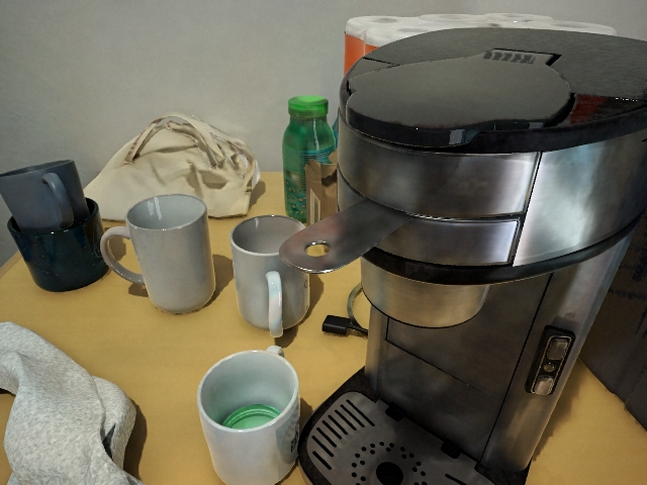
Which is nearest the camera out of the grey mug at pixel (36, 205) and the surface at (424, 207)?
surface at (424, 207)
Please determine whether the coffee maker component at pixel (359, 235) is closer to the camera than the tall white mug at pixel (183, 231). True or false?
true
Which is nearer to us in this shot, the surface at (493, 45) or the surface at (131, 278)?
surface at (493, 45)
distance from camera to the surface at (574, 417), in cm? Roughly is fine.
41
Not the pixel distance, the real one: how far is the coffee maker component at pixel (359, 235) from the surface at (367, 315), in cm? Roughly is fine.
39
whether the surface at (367, 315) is farther from the viewer than the surface at (546, 253)
True or false?
true
What's the camera's distance to the surface at (435, 477), in cm? Roughly is fine.
34
What is the true 3D distance from the grey mug at pixel (36, 205) to the surface at (424, 207), in cm? Roughly is fine.
51
